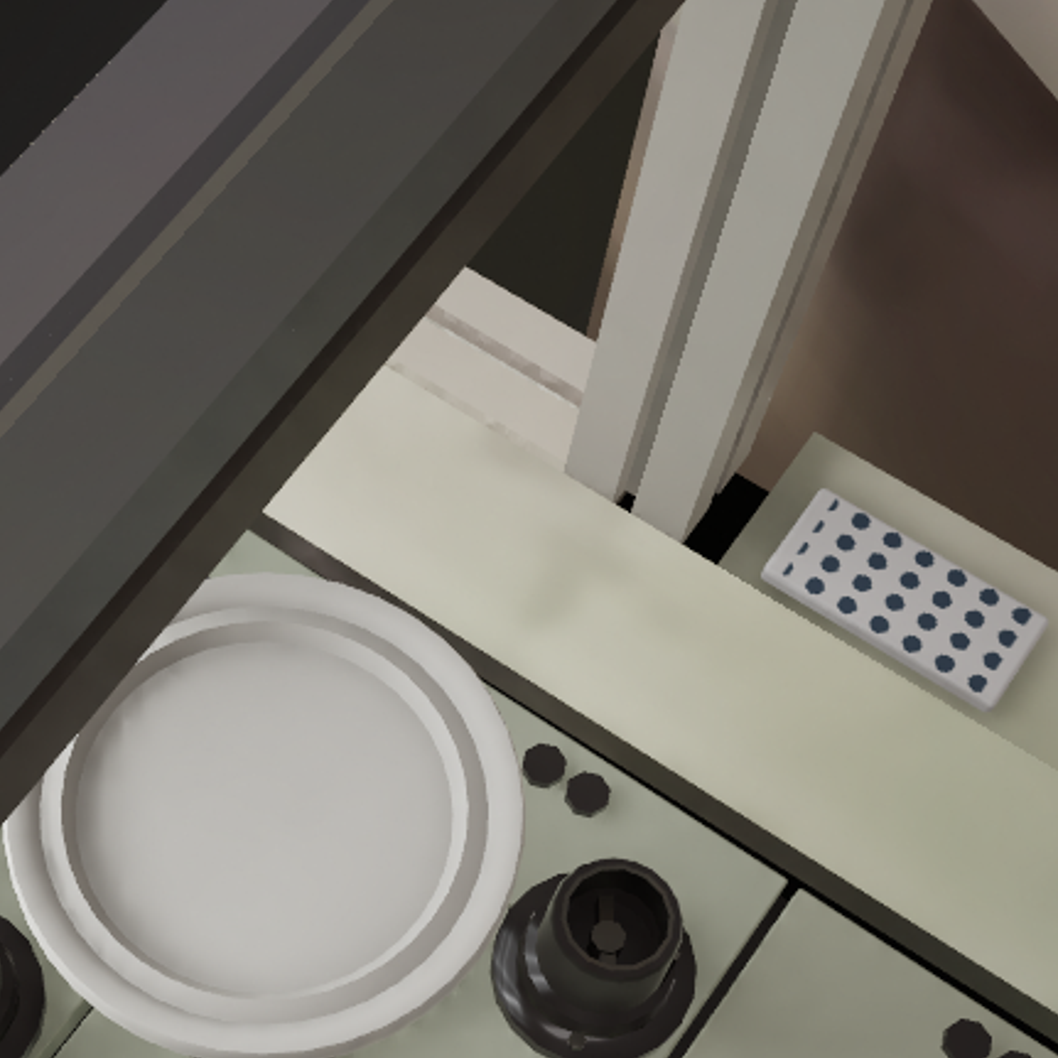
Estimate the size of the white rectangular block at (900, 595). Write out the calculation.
Real size ~ 8.1 cm
Endpoints: (791, 530), (1019, 667)
Size in the image = sqrt((1019 - 791)**2 + (667 - 530)**2) = 266 px
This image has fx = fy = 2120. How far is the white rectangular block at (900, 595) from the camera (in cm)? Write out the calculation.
Depth = focal length * real size / size in the image = 2120 * 8.1 / 266 = 64.6 cm
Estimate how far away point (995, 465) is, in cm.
110.3
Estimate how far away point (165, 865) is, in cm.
48.9
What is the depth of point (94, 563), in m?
0.273
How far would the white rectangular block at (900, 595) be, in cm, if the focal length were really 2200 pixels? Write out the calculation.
Depth = focal length * real size / size in the image = 2200 * 8.1 / 266 = 67.0 cm
